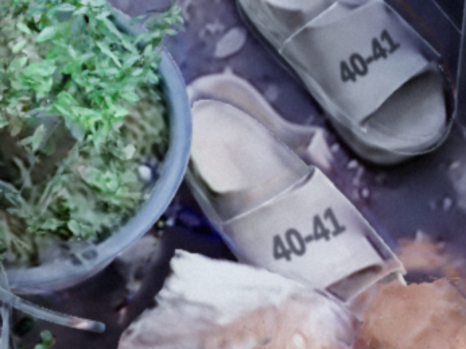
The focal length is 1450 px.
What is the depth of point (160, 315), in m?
1.202
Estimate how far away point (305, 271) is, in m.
1.243
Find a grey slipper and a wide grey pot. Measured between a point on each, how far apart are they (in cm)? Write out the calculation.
Grey slipper: pixel (410, 116), depth ≈ 138.3 cm
Wide grey pot: pixel (96, 74), depth ≈ 129.9 cm
Difference in the image plane ≈ 29.0 cm
Depth difference = 138.3 - 129.9 = 8.4 cm
Distance = sqrt(difference in the image plane^2 + depth difference^2) = sqrt(29.0^2 + 8.4^2) = 30.2 cm
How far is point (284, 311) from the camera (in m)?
1.214
